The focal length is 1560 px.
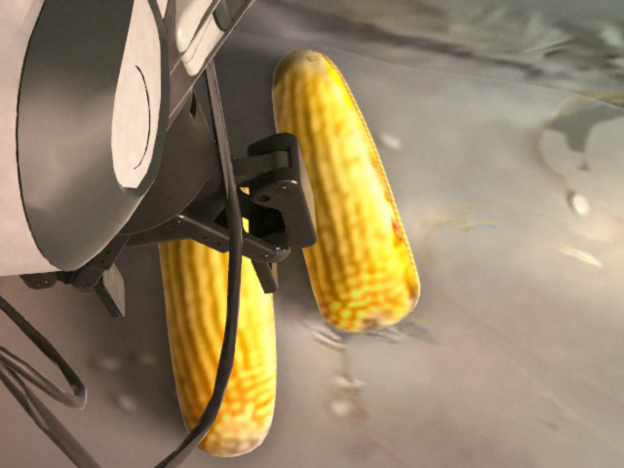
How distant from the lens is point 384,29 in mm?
887

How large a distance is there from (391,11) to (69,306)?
0.808 feet

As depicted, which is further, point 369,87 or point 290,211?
point 369,87

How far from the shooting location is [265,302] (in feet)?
2.73

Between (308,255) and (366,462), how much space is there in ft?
0.37

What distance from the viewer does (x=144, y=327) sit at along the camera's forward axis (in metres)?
0.88

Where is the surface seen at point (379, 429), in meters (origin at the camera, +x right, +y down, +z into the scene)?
(0.036, 0.104, 0.833)

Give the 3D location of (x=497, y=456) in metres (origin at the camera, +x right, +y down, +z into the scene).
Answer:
(0.097, 0.117, 0.818)

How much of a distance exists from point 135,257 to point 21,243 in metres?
0.43

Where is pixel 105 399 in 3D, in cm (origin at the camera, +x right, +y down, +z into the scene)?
(-11.4, 9.1, 86.2)

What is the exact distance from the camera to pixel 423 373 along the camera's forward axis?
0.84m

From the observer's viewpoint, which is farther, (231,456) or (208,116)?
(208,116)

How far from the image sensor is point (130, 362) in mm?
869

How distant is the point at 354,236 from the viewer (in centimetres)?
82.0

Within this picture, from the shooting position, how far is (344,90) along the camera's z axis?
0.88 metres

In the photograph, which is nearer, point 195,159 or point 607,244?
point 195,159

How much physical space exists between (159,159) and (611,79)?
1.401 ft

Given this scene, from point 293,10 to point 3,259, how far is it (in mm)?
467

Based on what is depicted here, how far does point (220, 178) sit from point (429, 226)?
0.735ft

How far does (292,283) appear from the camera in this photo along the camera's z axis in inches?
34.42

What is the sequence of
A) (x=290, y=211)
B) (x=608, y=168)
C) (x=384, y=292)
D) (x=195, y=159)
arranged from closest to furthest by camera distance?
1. (x=195, y=159)
2. (x=290, y=211)
3. (x=384, y=292)
4. (x=608, y=168)

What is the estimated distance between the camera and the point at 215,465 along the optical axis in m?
0.84

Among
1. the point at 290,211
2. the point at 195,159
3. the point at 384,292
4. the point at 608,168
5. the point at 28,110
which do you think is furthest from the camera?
the point at 608,168
